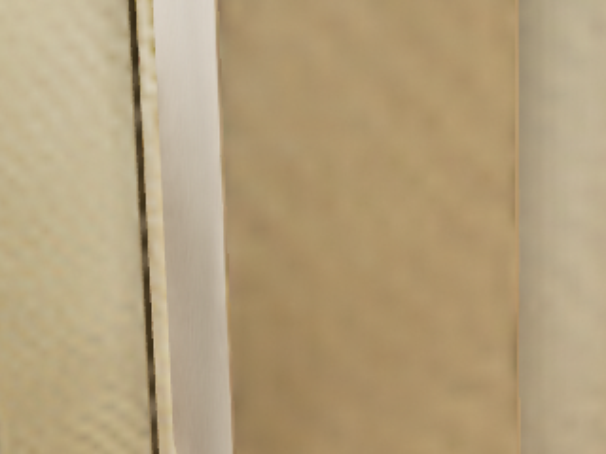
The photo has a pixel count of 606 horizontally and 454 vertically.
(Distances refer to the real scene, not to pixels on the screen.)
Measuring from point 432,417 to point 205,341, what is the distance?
3.0 centimetres

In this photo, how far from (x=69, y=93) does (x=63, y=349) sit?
4.6cm

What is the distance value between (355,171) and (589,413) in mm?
55

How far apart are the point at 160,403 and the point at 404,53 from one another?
0.438 ft

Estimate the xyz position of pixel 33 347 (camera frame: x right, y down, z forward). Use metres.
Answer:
(-0.049, 0.022, 0.240)

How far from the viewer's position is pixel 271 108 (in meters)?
0.125

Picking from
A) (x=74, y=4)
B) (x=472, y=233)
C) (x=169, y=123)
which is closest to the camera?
(x=472, y=233)

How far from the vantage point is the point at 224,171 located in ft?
0.410

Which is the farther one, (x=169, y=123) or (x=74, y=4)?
(x=74, y=4)

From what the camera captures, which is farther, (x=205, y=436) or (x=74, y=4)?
(x=74, y=4)

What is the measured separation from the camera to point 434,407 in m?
0.132

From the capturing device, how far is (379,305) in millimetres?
129

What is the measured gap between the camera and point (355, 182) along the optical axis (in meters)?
0.127

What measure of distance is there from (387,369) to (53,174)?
11.8 cm

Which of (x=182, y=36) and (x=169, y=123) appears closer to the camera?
(x=182, y=36)

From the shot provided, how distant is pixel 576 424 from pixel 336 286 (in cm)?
5.0

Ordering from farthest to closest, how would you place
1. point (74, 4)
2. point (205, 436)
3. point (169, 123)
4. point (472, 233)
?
point (74, 4) → point (169, 123) → point (205, 436) → point (472, 233)

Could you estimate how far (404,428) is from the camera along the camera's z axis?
132 millimetres

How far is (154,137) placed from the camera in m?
0.234

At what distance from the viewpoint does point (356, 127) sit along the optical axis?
127 millimetres

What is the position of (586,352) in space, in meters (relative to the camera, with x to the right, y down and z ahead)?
(0.034, 0.015, 0.162)

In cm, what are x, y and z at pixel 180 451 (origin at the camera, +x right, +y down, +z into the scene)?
(-1.8, 3.4, 20.2)

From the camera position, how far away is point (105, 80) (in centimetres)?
23.2
